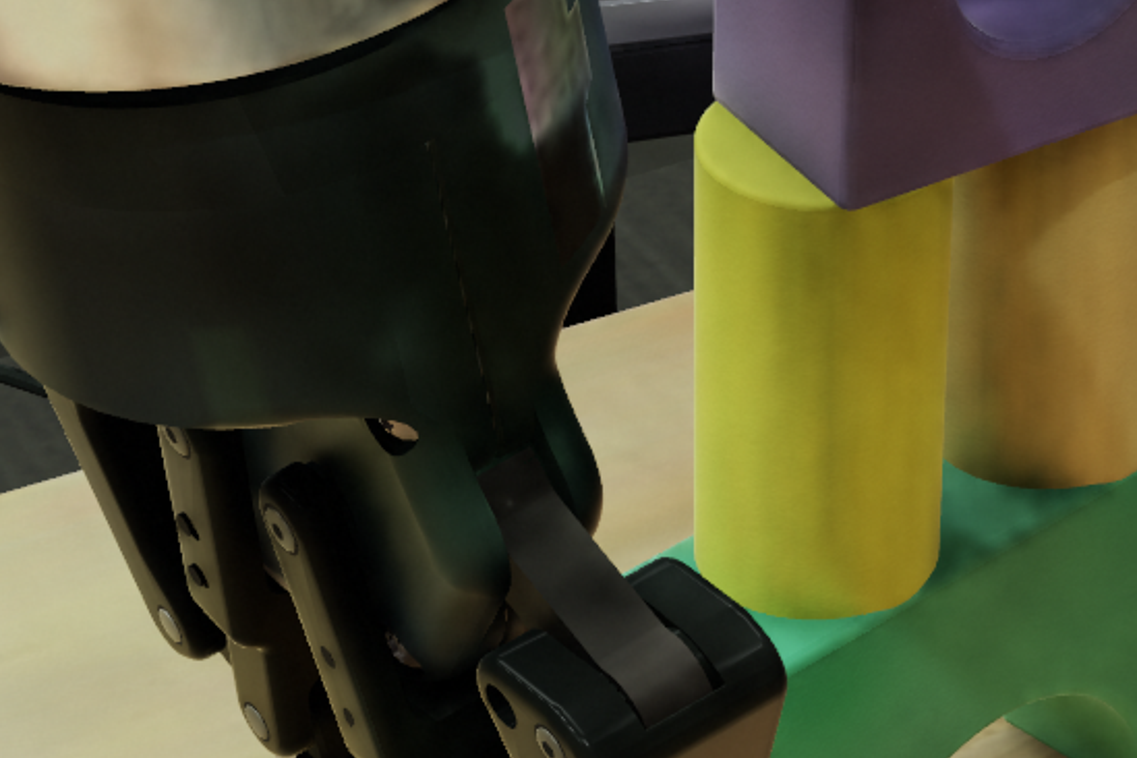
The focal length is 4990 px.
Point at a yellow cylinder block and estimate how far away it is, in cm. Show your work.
Pixel: (823, 295)
Endpoints: (694, 360), (946, 360)
Size in pixels = 946 - 694 = 252 px
Physical size ≈ 3.8 cm
Distance from the camera = focal length · physical size / size in pixels = 4990 · 3.8 / 252 = 75.2 cm
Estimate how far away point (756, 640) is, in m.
0.552
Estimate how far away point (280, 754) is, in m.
0.635
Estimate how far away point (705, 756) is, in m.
0.556
